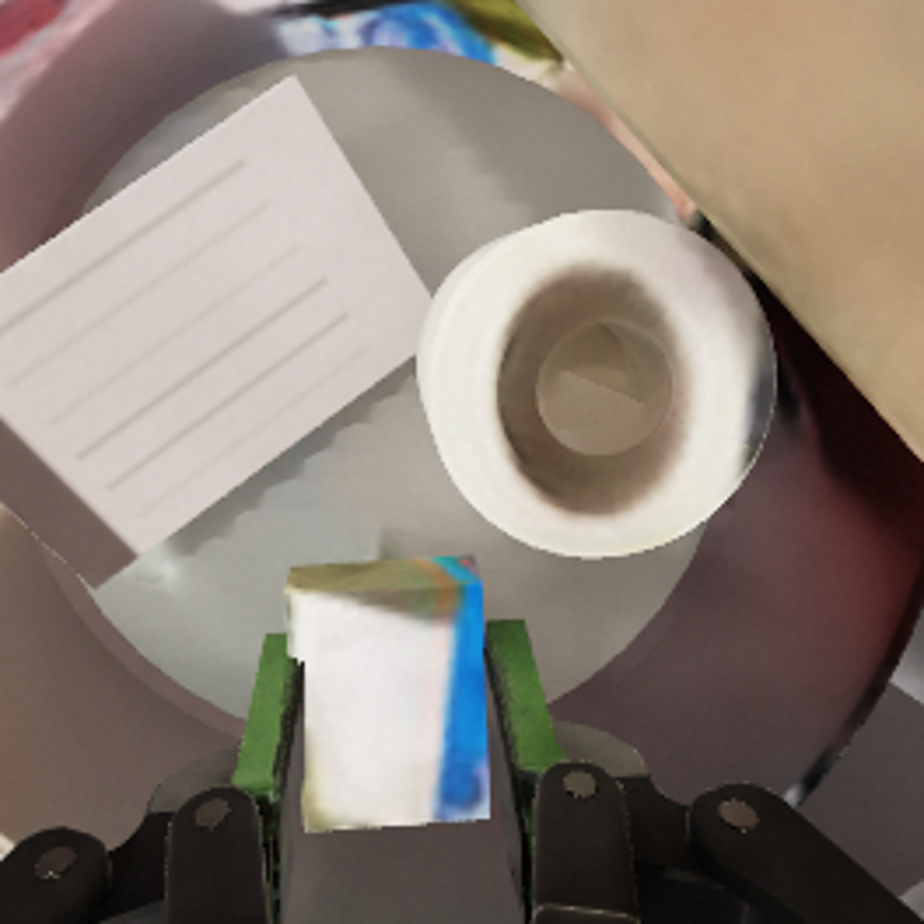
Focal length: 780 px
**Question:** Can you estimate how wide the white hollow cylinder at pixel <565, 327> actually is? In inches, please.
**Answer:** Roughly 2.2 in

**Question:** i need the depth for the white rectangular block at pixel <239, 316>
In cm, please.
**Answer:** Roughly 15.5 cm

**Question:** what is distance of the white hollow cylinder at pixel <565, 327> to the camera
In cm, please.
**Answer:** Roughly 12.6 cm

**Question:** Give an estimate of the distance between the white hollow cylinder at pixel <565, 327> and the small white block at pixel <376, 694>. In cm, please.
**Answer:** Roughly 7.3 cm

